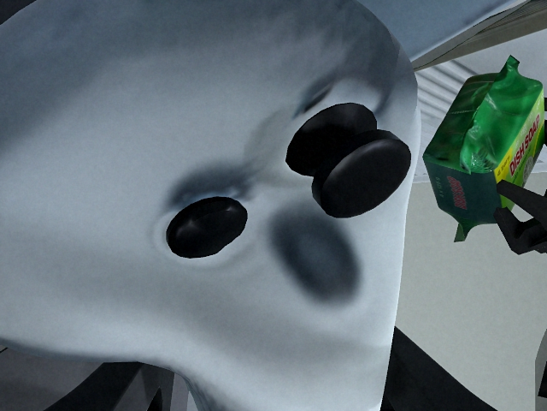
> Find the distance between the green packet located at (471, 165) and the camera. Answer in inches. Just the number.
15.2
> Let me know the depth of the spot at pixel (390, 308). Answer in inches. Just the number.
3.0
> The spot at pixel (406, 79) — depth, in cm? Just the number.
6.6
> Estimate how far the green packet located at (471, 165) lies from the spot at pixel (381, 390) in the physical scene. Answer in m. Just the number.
0.334
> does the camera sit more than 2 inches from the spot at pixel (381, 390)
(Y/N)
Y.
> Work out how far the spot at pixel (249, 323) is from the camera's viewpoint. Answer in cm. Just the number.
6.5
